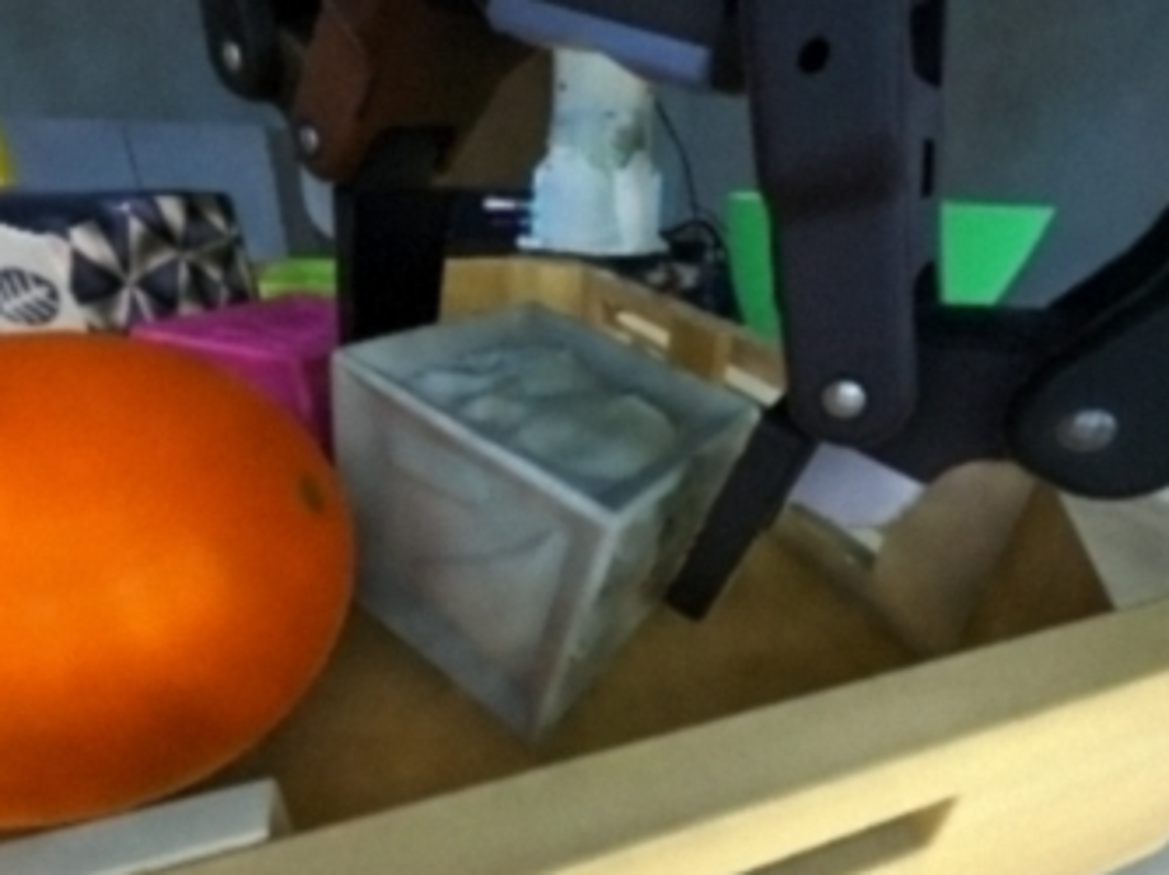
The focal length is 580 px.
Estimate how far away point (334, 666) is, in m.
0.121
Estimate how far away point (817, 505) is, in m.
0.074
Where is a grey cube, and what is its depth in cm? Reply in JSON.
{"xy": [512, 421], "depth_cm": 9.4}
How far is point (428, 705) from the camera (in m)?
0.113
